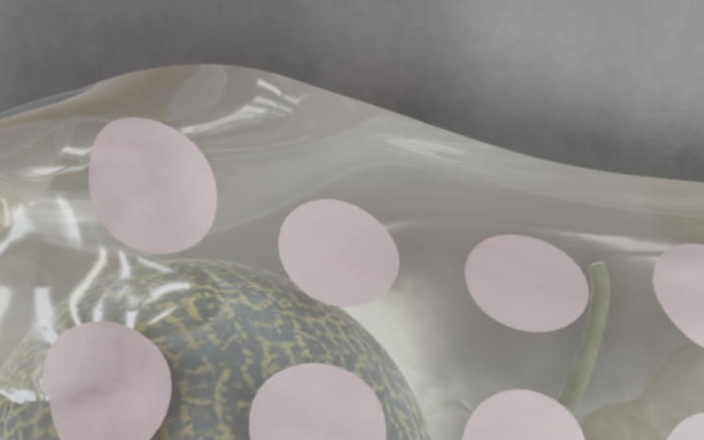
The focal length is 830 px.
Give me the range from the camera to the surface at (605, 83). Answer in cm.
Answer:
24.1 centimetres
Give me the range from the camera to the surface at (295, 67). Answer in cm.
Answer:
24.0 centimetres
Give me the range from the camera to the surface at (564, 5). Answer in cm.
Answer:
23.5 centimetres
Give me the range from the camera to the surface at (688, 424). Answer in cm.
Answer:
16.9 centimetres
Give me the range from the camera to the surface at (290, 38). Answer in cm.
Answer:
23.7 centimetres
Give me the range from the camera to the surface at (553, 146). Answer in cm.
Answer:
24.6 centimetres
